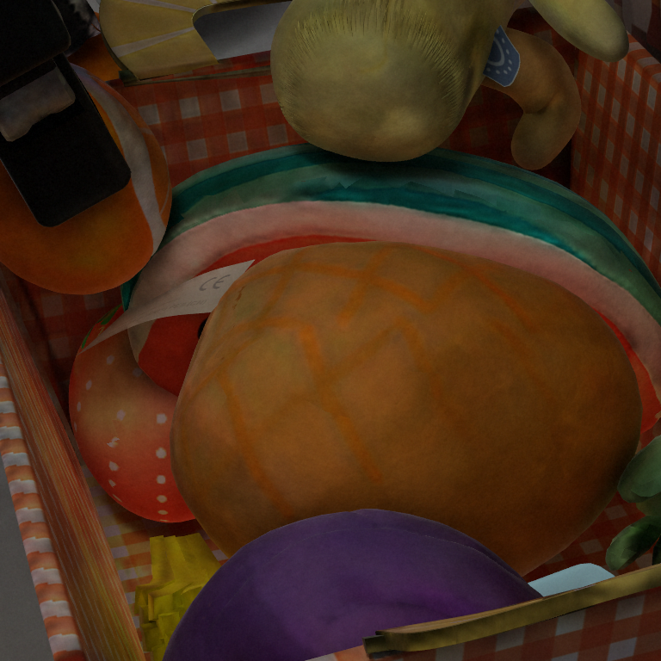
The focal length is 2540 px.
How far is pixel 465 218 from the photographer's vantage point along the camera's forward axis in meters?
0.575

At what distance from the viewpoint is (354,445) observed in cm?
51.1

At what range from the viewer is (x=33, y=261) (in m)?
0.568

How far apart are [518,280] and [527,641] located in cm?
13.1

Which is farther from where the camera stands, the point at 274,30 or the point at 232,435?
the point at 274,30

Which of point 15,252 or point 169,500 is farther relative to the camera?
point 169,500

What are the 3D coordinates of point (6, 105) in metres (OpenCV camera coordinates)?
(-0.066, -0.046, 0.513)

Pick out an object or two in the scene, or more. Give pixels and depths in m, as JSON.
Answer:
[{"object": "yellow plush toy", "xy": [348, 82], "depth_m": 0.557}]

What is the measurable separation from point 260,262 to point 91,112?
2.04 inches

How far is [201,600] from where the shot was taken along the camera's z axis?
482mm

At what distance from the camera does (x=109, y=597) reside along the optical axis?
0.546 meters

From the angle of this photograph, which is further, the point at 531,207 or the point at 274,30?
the point at 274,30

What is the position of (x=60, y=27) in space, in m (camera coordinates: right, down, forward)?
(-0.053, -0.059, 0.494)

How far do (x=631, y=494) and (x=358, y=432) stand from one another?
0.060 metres

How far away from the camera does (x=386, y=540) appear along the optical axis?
0.478 m

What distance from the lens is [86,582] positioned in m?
0.491

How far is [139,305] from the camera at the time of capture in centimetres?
59.8
